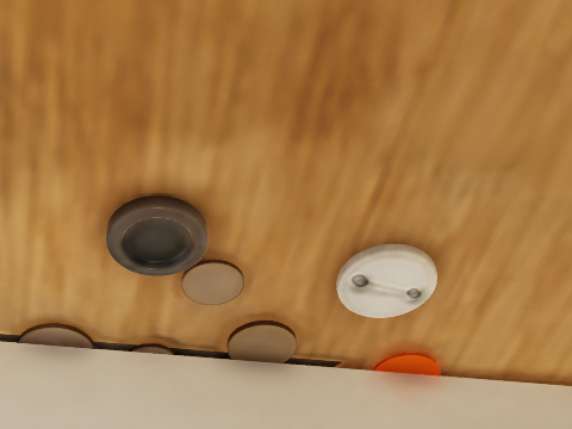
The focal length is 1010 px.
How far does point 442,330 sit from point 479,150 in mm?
72

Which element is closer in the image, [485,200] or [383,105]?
[383,105]

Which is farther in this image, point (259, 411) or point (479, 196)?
point (259, 411)

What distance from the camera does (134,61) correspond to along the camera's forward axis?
23.4 cm

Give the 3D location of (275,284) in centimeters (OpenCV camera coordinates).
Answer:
(-0.3, 2.0, 29.2)

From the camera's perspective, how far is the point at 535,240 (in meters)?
0.289

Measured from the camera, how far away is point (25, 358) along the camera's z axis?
0.961ft

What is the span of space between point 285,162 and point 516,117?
5.7cm

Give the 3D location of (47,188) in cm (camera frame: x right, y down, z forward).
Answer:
(-6.2, -0.7, 25.9)

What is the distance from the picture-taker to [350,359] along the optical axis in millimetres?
320

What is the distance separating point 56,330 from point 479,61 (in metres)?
0.141

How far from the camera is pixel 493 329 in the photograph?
0.315 metres

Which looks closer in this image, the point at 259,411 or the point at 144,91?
the point at 144,91

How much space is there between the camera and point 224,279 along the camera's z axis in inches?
11.23

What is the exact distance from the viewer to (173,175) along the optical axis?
0.852 ft

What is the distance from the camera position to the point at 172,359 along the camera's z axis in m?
0.306

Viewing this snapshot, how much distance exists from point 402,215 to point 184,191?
0.059m
